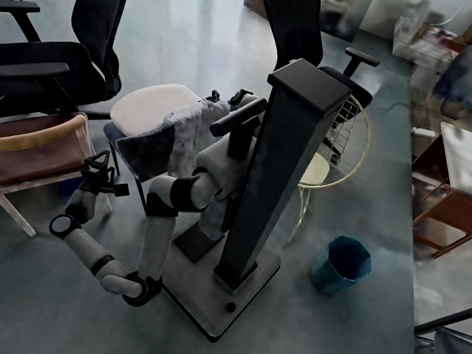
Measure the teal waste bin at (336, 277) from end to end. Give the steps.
Physical span ≈ 33.3 cm
Edges: (315, 284), (364, 247)
Span in pixels = √((364 - 315)² + (284 - 247)²) = 61 px
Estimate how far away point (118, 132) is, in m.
1.354
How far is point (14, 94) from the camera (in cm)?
134.0
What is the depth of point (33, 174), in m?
1.153
